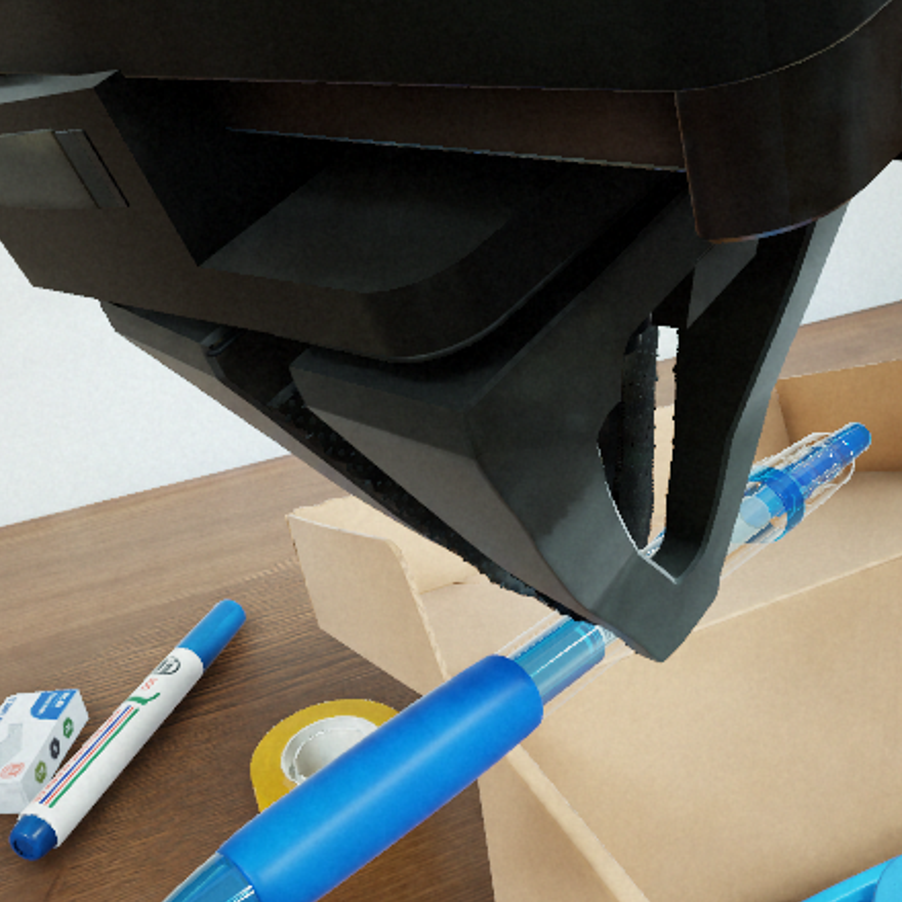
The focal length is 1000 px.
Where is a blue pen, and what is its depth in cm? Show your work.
Pixel: (279, 878)
Endpoints: (326, 765), (389, 848)
Span in the image = sqrt((389 - 326)^2 + (848 - 765)^2) = 104 px
Actual span ≈ 1.1 cm
Depth = focal length * actual span / span in the image = 1000 * 1.1 / 104 = 10.6 cm
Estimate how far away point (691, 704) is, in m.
0.23
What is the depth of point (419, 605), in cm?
20.1
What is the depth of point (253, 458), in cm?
61.1
